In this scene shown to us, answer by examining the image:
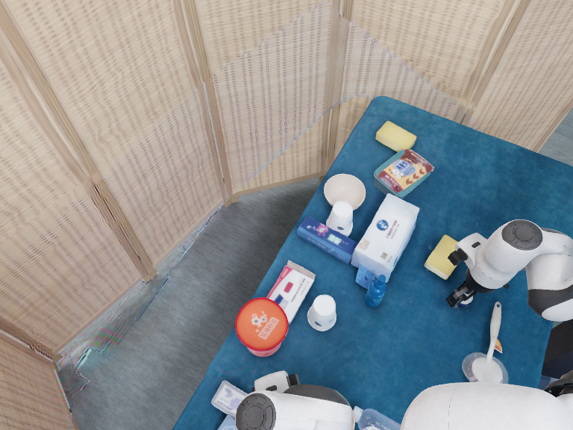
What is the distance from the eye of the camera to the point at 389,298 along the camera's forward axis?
119.8cm

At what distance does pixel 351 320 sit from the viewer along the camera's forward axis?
116.7 centimetres

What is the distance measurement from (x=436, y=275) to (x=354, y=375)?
0.351 meters

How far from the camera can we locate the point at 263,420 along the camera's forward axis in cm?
68.9

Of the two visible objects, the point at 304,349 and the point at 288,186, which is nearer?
the point at 304,349

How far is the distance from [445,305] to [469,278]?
0.158 meters

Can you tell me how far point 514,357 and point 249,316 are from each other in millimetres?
654

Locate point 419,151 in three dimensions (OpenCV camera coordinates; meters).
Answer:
(0.419, -0.201, 1.451)

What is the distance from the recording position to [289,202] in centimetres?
224.2

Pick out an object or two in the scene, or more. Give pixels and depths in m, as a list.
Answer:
- yellow sponge (392, 135): 1.441 m
- food package (417, 167): 1.310 m
- dark blue narrow box (324, 242): 1.237 m

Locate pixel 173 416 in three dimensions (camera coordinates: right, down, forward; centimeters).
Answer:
(-42.7, 76.2, 174.2)

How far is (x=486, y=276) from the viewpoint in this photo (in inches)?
38.94

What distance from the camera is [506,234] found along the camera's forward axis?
0.901 metres

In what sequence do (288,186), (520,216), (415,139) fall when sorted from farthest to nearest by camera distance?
(288,186) > (415,139) > (520,216)

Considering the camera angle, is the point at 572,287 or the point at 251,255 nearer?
the point at 572,287

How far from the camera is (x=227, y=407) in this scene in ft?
3.376

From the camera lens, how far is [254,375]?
109.5 centimetres

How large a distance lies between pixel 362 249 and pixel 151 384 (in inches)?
43.96
